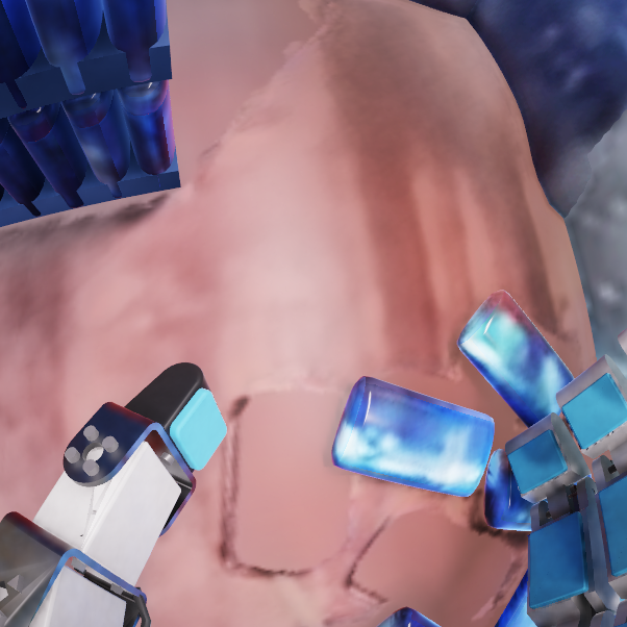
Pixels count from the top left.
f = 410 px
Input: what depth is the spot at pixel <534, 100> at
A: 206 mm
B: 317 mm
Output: A
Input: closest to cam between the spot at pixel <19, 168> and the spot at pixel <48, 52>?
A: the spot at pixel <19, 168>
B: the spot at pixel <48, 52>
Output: B
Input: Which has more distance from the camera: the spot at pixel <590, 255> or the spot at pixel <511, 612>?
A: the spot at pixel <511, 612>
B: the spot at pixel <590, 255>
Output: B
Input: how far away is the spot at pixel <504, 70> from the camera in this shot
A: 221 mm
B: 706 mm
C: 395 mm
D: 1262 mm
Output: A
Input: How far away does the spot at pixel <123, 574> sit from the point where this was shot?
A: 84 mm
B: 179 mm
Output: A
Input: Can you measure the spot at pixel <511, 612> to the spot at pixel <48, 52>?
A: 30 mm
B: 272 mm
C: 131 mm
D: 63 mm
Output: B
